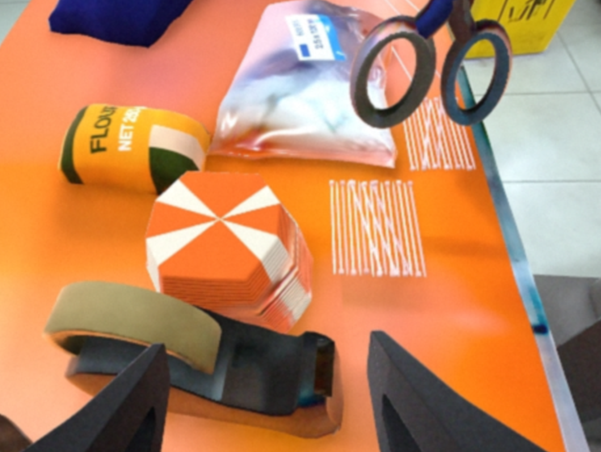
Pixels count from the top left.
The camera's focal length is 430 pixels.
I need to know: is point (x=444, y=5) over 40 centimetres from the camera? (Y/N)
N.
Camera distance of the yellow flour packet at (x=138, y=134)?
39.2 centimetres.
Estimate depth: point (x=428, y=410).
7.4 centimetres.
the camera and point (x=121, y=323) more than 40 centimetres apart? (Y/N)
N.
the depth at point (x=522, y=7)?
154.8 centimetres.
